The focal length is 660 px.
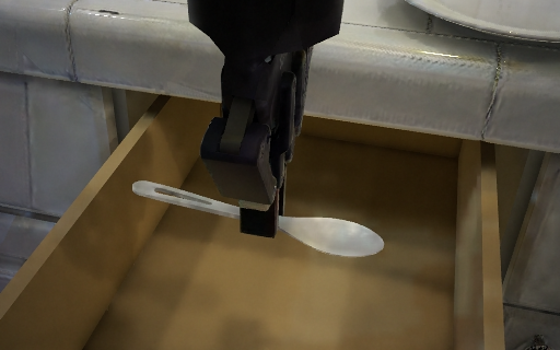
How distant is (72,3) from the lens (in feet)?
1.634

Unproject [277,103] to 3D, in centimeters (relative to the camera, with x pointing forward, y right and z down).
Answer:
(32.5, -0.1, -3.5)

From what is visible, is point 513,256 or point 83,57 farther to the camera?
point 513,256

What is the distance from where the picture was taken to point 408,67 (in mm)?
451

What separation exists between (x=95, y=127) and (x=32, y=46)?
8.4 centimetres

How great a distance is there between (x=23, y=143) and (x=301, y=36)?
384 mm

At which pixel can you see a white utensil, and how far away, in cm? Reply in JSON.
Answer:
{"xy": [334, 237], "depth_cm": 39.3}

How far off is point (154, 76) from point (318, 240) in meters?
0.198

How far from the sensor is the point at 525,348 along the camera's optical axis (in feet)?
1.941

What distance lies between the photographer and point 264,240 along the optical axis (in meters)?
0.578

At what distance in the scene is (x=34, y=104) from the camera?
0.561 m

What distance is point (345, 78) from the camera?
18.37 inches

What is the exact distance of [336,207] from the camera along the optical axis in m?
0.619

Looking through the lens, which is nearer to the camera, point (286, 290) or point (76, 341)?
point (76, 341)

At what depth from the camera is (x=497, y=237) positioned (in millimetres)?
435

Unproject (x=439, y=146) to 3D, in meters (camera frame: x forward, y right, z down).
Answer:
(0.689, 0.165, -0.030)

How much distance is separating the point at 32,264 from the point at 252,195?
0.524 feet
